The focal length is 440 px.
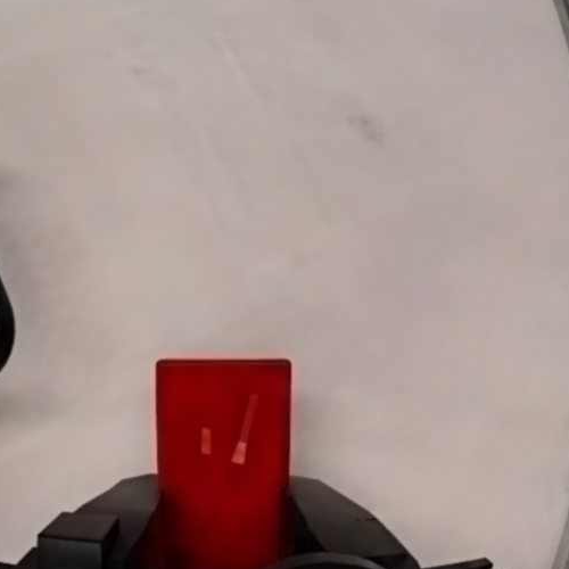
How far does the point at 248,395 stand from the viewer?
8.9 cm

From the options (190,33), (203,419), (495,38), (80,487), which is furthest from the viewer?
(495,38)

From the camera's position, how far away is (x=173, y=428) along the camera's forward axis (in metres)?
0.086

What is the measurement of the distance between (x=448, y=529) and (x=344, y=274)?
104 millimetres

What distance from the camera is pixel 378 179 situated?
153 millimetres

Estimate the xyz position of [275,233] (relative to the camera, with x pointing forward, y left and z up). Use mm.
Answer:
(145, 3, 17)

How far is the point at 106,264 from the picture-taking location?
0.136m

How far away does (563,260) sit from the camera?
0.162m

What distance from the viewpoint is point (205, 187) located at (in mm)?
144

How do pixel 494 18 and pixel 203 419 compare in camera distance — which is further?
pixel 494 18

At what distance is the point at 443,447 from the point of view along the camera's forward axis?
0.143m

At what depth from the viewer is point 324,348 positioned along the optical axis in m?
0.142

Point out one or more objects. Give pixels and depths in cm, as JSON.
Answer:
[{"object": "red block", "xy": [228, 418], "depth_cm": 8.8}]

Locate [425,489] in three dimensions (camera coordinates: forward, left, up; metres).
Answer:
(0.140, -0.053, -0.072)

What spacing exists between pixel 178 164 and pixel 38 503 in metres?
0.130

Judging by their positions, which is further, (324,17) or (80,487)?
(324,17)

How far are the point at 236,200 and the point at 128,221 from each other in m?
0.037

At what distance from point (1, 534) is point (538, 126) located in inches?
11.07
